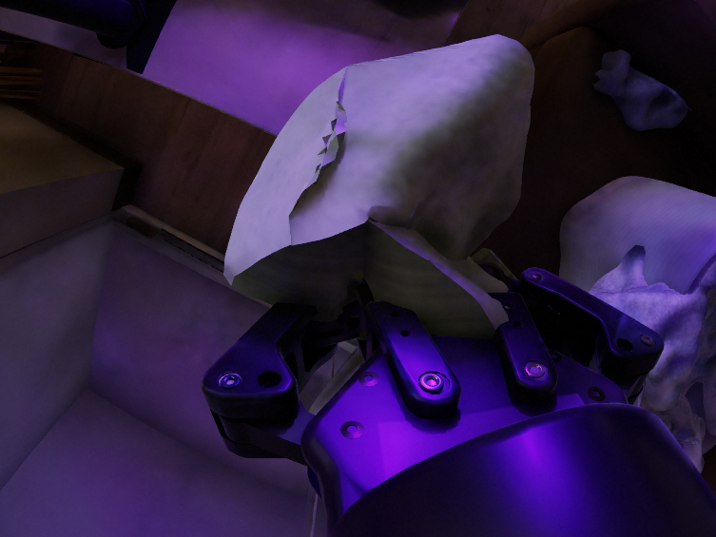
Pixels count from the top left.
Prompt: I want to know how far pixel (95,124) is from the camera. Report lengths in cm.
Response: Roughly 93.5 centimeters from the viewpoint.

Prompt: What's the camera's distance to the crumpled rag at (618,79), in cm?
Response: 44.3 centimeters, roughly.

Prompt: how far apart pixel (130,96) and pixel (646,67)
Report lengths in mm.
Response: I'd say 1295 millimeters.

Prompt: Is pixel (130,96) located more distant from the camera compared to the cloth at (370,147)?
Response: Yes

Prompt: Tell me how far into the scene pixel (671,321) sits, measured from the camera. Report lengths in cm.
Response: Somewhere near 26.0 centimeters.

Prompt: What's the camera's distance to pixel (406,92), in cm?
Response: It's 9.7 centimeters away.

